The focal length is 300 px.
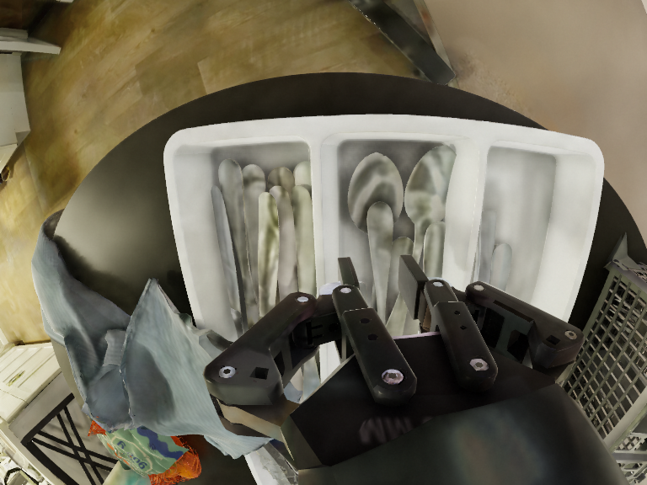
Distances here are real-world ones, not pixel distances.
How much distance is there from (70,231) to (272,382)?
0.334m

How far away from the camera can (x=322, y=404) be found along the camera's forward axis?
0.071 m

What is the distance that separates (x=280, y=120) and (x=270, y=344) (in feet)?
0.380

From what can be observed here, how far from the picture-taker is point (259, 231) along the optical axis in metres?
0.208

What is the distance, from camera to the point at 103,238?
25.2 cm

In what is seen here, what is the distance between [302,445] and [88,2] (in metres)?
1.728

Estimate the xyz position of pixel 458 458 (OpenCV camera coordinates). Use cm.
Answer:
(1.9, 3.0, 3.1)

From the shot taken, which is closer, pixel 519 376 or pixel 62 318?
pixel 519 376

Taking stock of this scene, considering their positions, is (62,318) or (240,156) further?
(62,318)

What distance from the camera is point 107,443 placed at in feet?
1.117

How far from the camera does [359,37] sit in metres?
0.764

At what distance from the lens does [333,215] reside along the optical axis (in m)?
0.193

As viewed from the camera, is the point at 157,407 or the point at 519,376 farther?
the point at 157,407

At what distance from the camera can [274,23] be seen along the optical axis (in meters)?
0.773

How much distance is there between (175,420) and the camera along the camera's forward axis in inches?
8.87

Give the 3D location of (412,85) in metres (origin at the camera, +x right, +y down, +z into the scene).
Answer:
(0.060, -0.106, 0.176)

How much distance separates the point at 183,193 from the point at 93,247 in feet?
0.592
